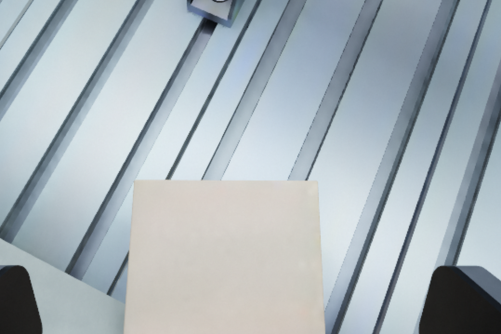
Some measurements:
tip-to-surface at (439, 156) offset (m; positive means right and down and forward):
[0.106, -0.007, 0.102]
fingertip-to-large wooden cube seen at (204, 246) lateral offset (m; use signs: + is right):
-0.008
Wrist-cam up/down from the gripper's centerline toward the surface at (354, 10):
up
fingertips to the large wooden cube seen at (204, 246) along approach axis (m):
0.025
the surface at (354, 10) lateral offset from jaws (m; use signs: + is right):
0.070
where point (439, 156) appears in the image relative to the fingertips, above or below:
above
